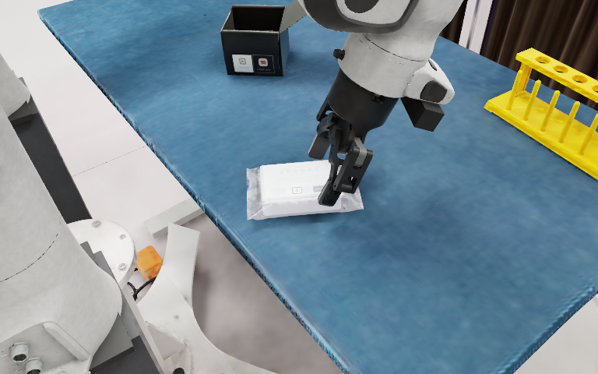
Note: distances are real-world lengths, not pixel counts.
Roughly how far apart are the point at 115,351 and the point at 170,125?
39.4cm

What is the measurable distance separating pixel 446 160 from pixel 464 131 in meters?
0.08

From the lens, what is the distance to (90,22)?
3.490ft

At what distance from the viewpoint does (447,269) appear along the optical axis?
568 millimetres

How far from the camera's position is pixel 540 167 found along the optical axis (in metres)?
0.69

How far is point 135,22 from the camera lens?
3.468 ft

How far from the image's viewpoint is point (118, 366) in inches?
21.02

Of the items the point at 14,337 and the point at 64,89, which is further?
the point at 64,89

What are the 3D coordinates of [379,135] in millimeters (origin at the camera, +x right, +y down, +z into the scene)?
(125, -80, 750)

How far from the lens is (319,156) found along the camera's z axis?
0.67 m

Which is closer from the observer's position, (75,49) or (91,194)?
(75,49)

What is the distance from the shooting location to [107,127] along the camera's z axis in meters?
1.99

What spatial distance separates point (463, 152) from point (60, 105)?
1.92m

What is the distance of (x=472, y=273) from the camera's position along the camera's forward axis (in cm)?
56.2

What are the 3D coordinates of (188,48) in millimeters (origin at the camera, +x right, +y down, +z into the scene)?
(-221, -276, 965)

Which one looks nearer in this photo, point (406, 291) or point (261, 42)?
point (406, 291)

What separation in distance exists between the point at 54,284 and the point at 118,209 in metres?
1.27
